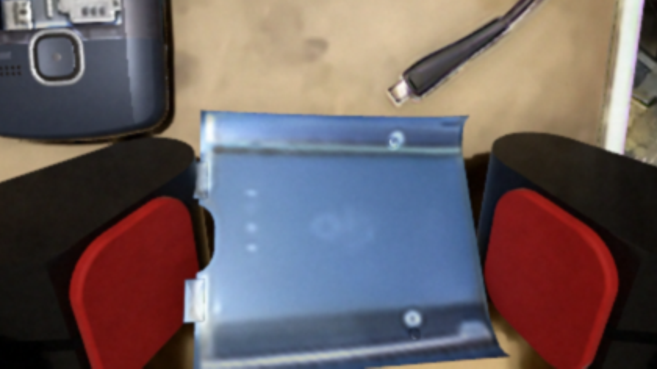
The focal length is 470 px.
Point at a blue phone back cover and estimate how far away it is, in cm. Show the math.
Pixel: (351, 283)
Edges: (214, 239), (475, 239)
Span in the image = 475 - 214 = 261 px
Physical span: about 6.5 cm
Depth = focal length * physical span / span in the image = 470 * 6.5 / 261 = 11.7 cm
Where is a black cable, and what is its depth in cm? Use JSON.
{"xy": [416, 85], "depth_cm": 14.6}
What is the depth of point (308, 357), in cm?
10.1
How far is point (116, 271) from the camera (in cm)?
8.8
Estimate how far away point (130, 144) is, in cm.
11.6
